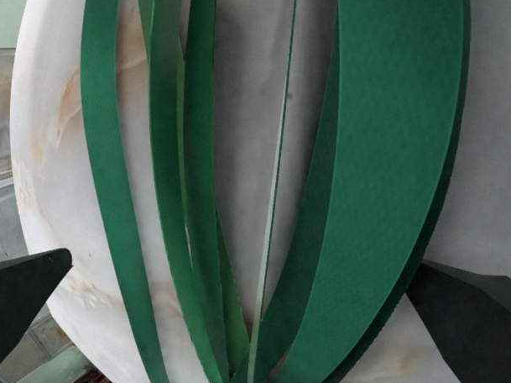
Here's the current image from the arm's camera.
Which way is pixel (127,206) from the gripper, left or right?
left
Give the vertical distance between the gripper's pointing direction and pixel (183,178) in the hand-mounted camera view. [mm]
up by 22 mm
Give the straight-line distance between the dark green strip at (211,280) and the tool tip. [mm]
approx. 18 mm
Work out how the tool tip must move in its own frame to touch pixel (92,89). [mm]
left by 60 mm, then up by 60 mm, then forward by 19 mm
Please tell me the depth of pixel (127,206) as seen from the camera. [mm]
approx. 102 mm
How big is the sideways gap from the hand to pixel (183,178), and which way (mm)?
left by 17 mm
